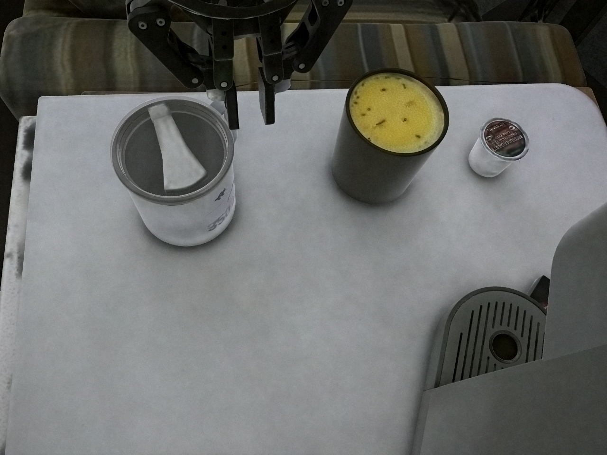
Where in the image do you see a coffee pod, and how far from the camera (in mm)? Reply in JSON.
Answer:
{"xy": [514, 142], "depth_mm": 491}

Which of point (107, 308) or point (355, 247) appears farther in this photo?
point (355, 247)

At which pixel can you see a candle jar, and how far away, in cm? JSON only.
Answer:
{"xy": [372, 156], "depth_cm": 41.7}

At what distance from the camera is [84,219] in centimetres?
46.4

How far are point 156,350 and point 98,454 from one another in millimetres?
86

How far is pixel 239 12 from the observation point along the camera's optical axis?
0.775 ft

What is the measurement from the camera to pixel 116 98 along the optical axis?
0.52 metres

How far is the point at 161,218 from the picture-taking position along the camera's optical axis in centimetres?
40.3

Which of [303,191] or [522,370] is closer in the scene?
[522,370]

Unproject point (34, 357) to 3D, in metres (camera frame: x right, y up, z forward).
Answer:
(-0.220, -0.106, 0.414)

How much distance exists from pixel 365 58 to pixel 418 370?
0.39 metres

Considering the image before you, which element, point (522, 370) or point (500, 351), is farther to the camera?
point (500, 351)

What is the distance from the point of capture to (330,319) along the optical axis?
452mm

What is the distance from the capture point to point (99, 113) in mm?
509

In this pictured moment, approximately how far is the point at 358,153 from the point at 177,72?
0.17 metres

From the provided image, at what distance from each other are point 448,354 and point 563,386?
0.630ft

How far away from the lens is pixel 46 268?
1.454 feet

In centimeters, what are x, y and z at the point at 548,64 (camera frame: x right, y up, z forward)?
(32.5, 21.7, 67.3)

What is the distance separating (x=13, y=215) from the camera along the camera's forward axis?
0.49m
